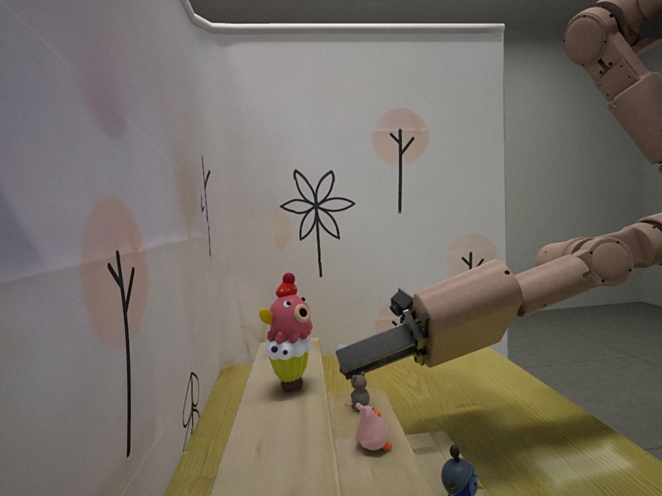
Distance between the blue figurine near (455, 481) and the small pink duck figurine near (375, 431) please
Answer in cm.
7.0 cm
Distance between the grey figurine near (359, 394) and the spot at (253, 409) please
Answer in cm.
12.9 cm
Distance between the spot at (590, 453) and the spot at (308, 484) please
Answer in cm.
41.4 cm
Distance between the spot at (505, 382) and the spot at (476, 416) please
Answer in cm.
12.7 cm
